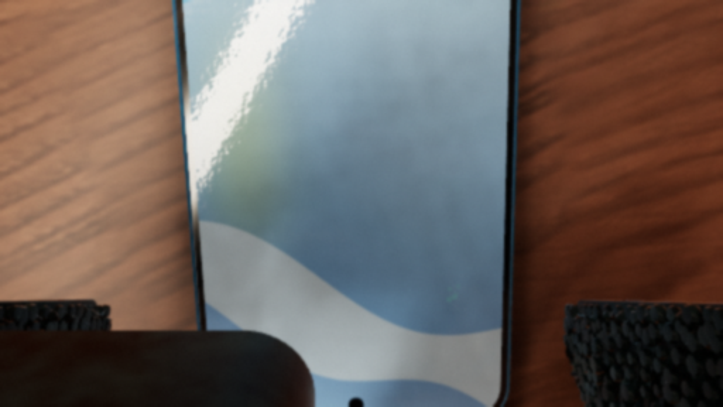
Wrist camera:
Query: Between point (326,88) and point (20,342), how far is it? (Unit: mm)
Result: 107 mm.
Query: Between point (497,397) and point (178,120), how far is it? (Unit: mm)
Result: 102 mm.
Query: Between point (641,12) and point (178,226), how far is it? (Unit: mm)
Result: 120 mm.
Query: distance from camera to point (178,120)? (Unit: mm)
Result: 166 mm.
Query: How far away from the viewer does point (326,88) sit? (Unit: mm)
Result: 156 mm.
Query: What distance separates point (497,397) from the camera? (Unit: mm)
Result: 172 mm.
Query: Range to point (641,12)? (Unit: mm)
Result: 160 mm.
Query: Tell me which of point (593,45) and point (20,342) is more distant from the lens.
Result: Point (593,45).
